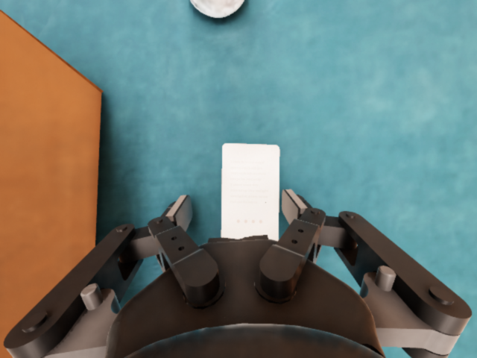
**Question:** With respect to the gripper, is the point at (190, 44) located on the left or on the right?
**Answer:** left

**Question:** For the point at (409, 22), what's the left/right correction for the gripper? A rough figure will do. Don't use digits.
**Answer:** right by seven inches

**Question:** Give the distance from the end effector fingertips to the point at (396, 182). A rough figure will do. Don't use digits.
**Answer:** six inches

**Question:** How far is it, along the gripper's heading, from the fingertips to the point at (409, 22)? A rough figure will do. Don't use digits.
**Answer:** three inches

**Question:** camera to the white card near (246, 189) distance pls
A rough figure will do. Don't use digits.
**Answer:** six inches

